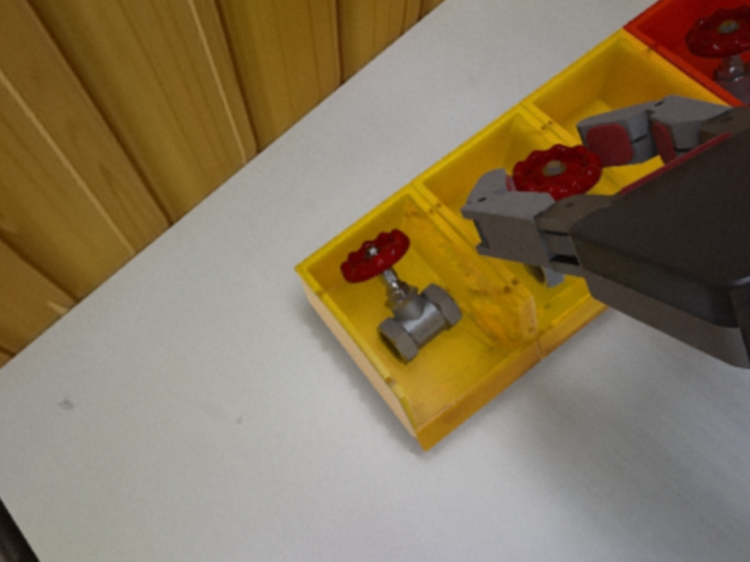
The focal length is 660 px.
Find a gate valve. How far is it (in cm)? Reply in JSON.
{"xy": [407, 311], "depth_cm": 54.2}
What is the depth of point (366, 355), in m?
0.50
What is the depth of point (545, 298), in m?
0.58
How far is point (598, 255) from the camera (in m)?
0.32
